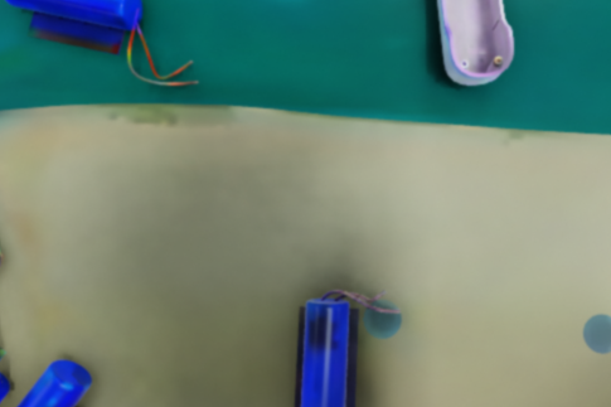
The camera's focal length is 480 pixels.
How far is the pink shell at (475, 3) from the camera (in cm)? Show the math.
Physical size ~ 2.8 cm
Opposite edges: (438, 8), (502, 1)
Apparent size = sqrt((502 - 438)**2 + (8 - 1)**2) = 64 px
Depth = focal length * physical size / apparent size = 480 * 2.8 / 64 = 21.0 cm
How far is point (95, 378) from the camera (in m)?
0.211
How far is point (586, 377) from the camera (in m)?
0.211
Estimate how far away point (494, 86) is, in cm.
23.7
